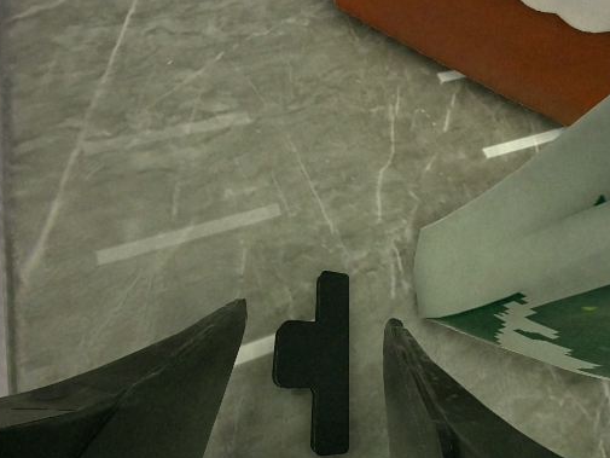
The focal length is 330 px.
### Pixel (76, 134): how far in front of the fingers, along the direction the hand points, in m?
0.138 m

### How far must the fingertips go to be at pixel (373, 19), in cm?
28.5 cm

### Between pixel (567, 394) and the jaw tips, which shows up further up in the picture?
The jaw tips

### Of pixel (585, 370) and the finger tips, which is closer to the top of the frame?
The finger tips

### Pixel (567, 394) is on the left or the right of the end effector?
Right

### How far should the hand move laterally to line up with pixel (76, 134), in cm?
19.0 cm to the left

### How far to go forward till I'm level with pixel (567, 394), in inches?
0.2 in

